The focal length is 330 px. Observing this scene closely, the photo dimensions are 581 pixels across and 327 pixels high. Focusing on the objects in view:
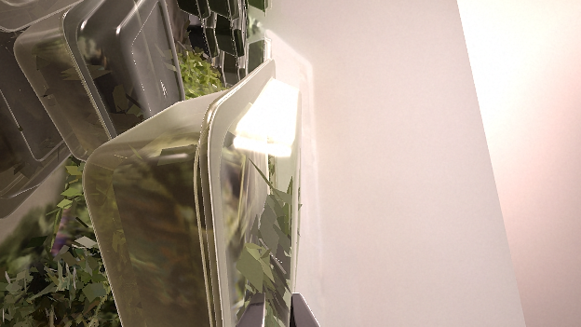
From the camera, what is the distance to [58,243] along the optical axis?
29.6 cm

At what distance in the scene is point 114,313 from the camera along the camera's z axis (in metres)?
0.317

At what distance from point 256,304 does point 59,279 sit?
238 mm

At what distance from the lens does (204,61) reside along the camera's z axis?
662 millimetres

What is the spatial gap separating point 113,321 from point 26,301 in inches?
3.42

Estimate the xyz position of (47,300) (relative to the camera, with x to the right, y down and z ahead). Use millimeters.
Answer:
(-202, 114, 276)

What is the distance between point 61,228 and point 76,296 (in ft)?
0.202

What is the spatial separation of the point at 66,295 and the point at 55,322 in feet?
0.104

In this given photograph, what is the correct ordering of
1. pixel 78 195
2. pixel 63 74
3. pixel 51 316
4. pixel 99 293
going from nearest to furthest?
pixel 63 74
pixel 99 293
pixel 51 316
pixel 78 195

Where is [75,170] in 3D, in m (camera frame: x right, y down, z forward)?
(-0.200, 0.006, 0.310)

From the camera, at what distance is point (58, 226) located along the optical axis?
0.301 m

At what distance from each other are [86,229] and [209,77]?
412 mm

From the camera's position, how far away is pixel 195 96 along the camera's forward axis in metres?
0.566

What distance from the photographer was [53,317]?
10.75 inches

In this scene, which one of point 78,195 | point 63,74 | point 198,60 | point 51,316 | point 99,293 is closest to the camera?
point 63,74

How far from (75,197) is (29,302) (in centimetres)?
9.2

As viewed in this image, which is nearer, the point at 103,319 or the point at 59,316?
the point at 59,316

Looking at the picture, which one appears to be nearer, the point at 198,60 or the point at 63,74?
the point at 63,74

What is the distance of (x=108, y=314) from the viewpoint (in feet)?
1.032

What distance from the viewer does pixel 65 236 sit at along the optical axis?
300 mm

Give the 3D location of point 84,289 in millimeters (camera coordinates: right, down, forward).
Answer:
(-166, 101, 267)

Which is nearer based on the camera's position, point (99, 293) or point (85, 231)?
point (99, 293)

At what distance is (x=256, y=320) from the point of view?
82 millimetres
